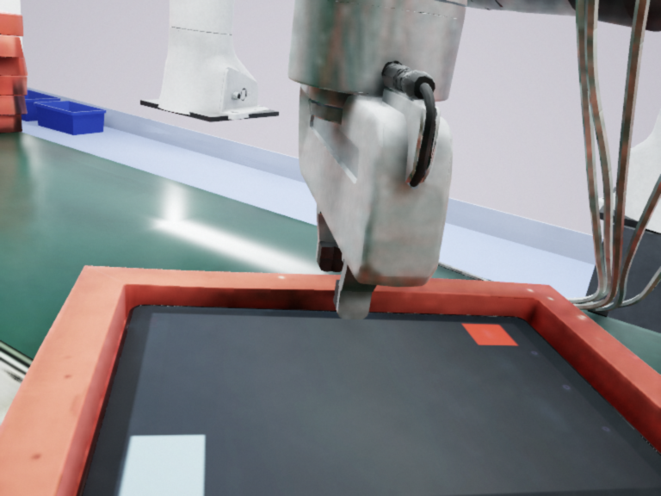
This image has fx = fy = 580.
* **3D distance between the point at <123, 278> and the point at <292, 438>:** 5.9 inches.
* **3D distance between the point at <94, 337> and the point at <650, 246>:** 25.5 inches.
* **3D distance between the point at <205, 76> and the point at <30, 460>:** 35.6 inches.
